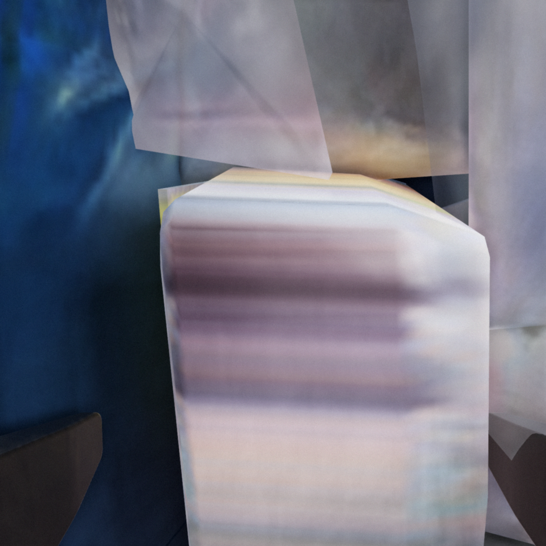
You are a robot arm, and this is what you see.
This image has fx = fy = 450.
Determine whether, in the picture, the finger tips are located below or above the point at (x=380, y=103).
below

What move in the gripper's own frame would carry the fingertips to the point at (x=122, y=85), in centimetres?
left by 4; up by 8; forward by 2

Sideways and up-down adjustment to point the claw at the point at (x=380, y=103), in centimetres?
right by 2; up by 8

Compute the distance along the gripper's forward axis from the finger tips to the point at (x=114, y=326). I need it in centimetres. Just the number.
2

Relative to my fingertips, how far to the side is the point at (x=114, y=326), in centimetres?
left by 5

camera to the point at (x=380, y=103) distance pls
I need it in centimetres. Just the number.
11

